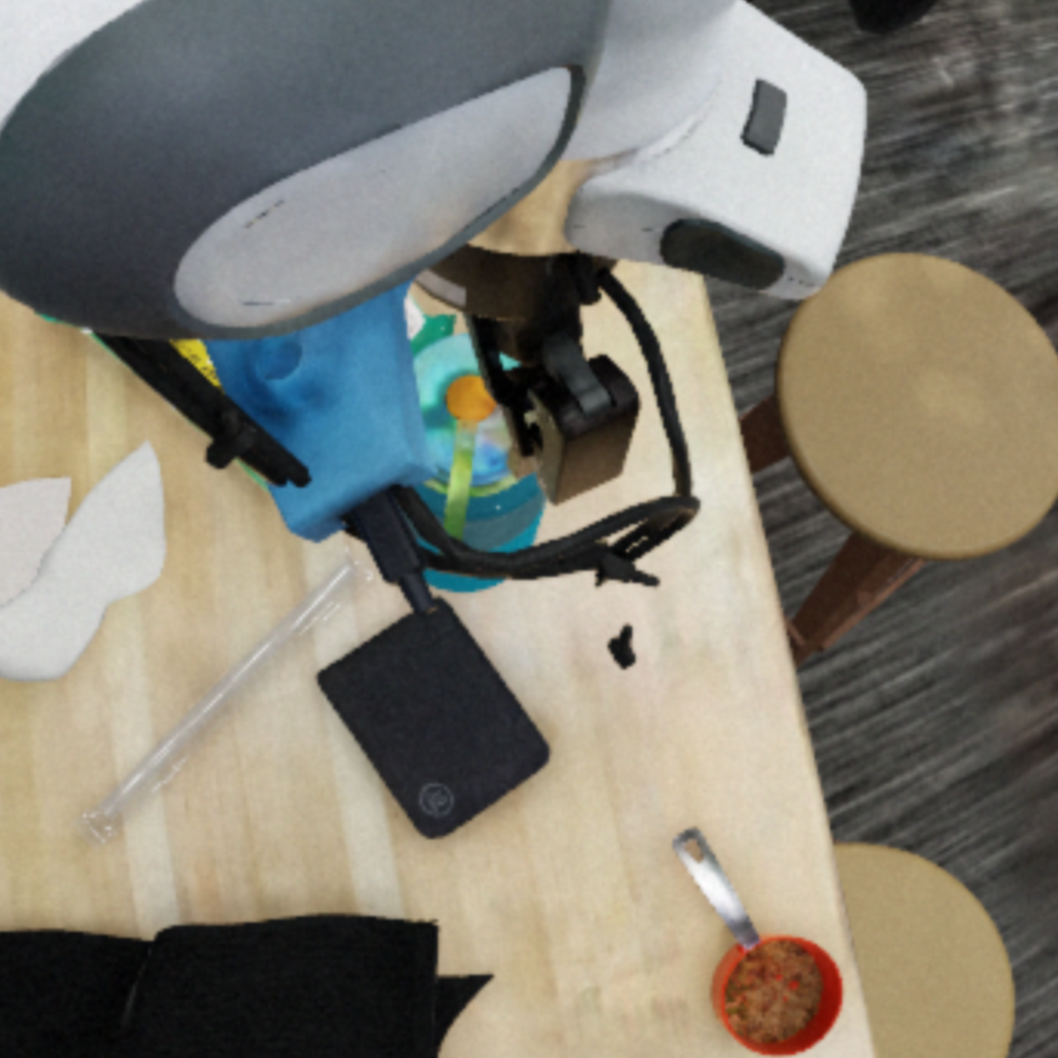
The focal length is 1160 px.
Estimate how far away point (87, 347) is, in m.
0.71
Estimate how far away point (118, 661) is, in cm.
64.5
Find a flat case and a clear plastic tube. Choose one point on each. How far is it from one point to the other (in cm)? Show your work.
Flat case: at (458, 769), depth: about 63.8 cm
Clear plastic tube: at (269, 655), depth: about 65.2 cm
Difference in the image plane: about 12.9 cm
Depth difference = 65.2 - 63.8 = 1.4 cm
Straight-line distance = sqrt(difference in the image plane^2 + depth difference^2) = sqrt(12.9^2 + 1.4^2) = 13.0 cm
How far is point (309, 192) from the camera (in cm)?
15.6
